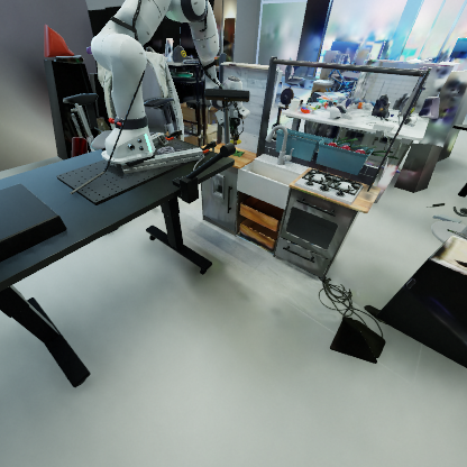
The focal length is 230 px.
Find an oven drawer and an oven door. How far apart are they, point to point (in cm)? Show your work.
Oven drawer: at (296, 255), depth ≈ 145.1 cm
Oven door: at (303, 223), depth ≈ 132.4 cm
Gap in the image plane ≈ 19.3 cm
Depth gap = 145.1 - 132.4 = 12.7 cm
Distance = √(gap in the image plane² + depth gap²) = √(19.3² + 12.7²) = 23.1 cm
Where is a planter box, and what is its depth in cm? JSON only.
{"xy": [311, 143], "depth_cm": 126.3}
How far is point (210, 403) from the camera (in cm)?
95.9
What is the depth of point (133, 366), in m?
1.059
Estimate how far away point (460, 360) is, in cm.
107.8
